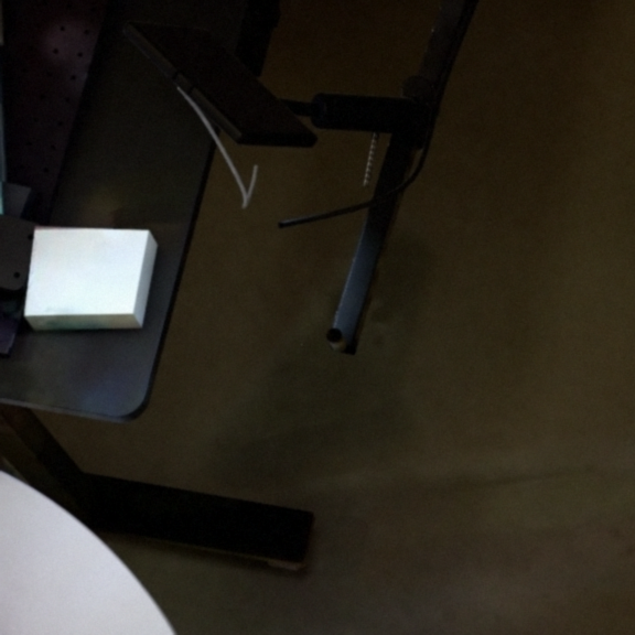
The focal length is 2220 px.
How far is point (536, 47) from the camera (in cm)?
311.4
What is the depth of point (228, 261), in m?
3.04
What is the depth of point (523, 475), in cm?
289.7
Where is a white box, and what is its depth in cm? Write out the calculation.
Location: (101, 261)
Endpoints: (28, 277), (150, 281)
Size in the image = sqrt((150 - 28)^2 + (281 - 277)^2) = 122 px
Real size ≈ 11.4 cm
Depth = focal length * real size / size in the image = 2220 * 11.4 / 122 = 207.4 cm
